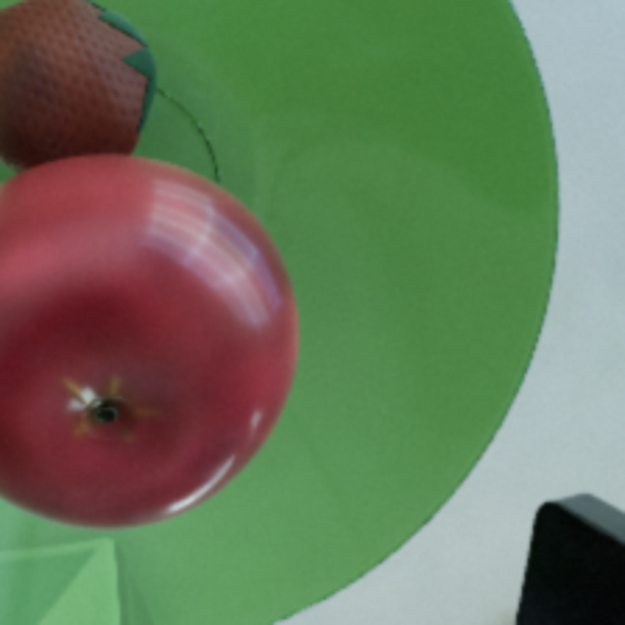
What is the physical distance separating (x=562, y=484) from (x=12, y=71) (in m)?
0.257

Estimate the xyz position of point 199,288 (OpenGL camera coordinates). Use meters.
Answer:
(-0.017, 0.003, -0.088)

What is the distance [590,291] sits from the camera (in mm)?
218

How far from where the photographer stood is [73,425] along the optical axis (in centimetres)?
9.2

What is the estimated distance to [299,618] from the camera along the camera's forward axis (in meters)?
0.228

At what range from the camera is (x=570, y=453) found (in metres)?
0.244

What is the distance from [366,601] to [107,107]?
21.5cm

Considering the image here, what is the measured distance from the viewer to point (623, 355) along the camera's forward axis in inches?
9.31

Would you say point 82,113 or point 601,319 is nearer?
point 82,113

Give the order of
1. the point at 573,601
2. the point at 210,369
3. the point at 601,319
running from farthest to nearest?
the point at 601,319 → the point at 210,369 → the point at 573,601

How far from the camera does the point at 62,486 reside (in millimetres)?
94

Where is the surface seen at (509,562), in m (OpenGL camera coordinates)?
(0.094, -0.114, -0.256)

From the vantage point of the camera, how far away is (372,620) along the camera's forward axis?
0.241m

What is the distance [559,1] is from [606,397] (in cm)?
15.7

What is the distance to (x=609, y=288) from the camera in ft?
0.728

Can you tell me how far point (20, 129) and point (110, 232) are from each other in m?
0.039

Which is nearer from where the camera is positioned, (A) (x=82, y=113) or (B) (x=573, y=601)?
(B) (x=573, y=601)
